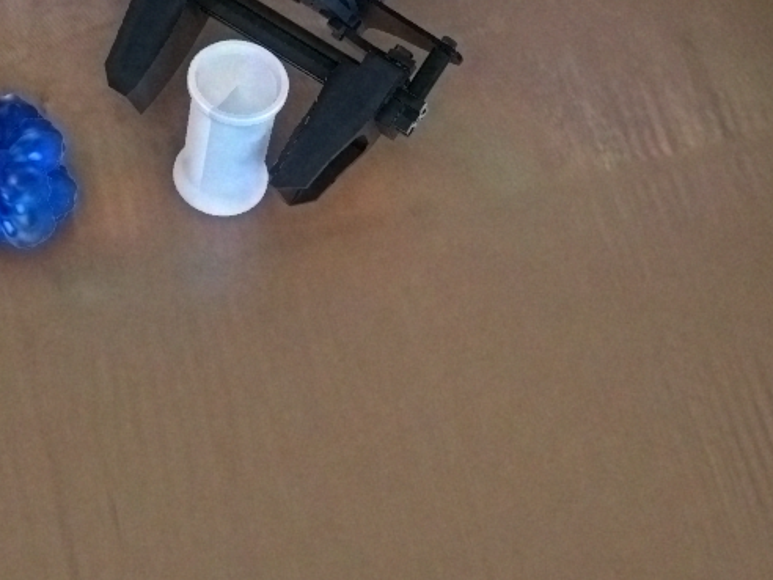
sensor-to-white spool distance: 0.493 meters
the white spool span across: 0.024 meters
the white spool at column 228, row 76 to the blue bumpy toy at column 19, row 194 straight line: 0.069 meters
